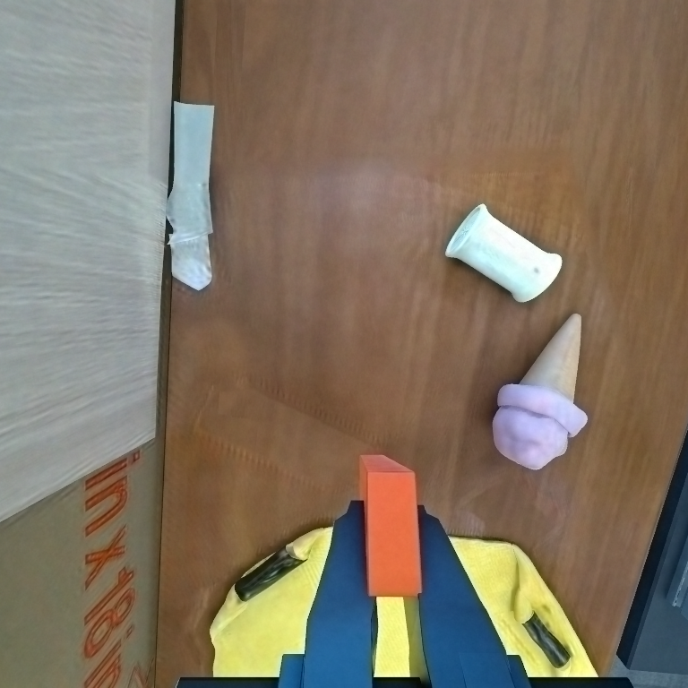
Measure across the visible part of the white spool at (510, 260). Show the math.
Actual size ≈ 5.6 cm
Edge pixels: (459, 226), (548, 286)
Size in the image = √((548 − 459)² + (286 − 226)²) = 107 px
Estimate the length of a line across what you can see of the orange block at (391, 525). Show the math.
Actual size ≈ 1.4 cm
Edge pixels: (365, 527), (418, 524)
Size in the image = √((418 − 365)² + (527 − 524)²) = 53 px
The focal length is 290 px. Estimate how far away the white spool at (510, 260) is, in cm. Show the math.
Distance from the camera = focal length × actual size / size in the image = 290 × 5.6 / 107 = 15.2 cm
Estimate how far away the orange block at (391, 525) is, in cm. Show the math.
Distance from the camera = focal length × actual size / size in the image = 290 × 1.4 / 53 = 7.7 cm
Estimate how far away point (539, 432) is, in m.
0.146
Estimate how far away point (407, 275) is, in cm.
17.2
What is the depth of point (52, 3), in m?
0.100
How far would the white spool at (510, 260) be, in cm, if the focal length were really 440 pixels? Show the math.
Distance from the camera = focal length × actual size / size in the image = 440 × 5.6 / 107 = 23.0 cm
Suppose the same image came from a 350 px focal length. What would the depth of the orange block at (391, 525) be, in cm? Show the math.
Distance from the camera = focal length × actual size / size in the image = 350 × 1.4 / 53 = 9.2 cm
